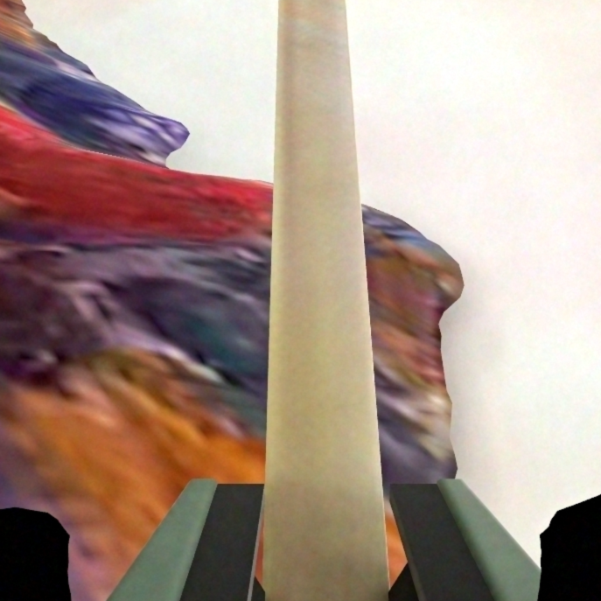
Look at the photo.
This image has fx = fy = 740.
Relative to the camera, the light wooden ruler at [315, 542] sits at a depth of 125 millimeters.
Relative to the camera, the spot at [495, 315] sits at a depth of 331 millimeters.
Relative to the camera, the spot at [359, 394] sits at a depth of 143 millimeters.
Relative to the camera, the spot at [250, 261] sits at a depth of 273 millimeters.
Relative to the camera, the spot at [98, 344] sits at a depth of 208 millimeters.
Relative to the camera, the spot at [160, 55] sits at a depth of 487 millimeters.
